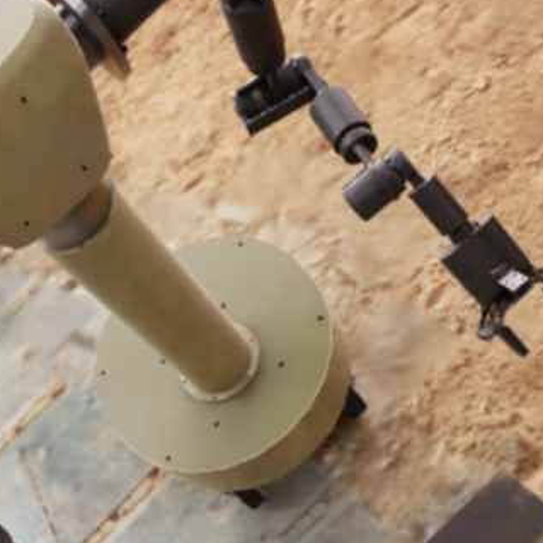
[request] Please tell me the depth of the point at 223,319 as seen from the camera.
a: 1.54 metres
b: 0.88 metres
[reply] a
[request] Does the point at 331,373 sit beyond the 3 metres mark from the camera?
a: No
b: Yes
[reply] a
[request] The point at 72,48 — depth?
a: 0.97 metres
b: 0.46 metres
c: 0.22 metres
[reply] a
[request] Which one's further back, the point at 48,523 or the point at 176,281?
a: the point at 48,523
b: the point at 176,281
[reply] a
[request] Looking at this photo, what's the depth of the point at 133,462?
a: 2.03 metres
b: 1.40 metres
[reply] a
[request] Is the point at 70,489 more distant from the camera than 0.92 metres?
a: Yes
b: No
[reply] a
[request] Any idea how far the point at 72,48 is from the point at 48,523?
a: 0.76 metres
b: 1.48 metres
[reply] b
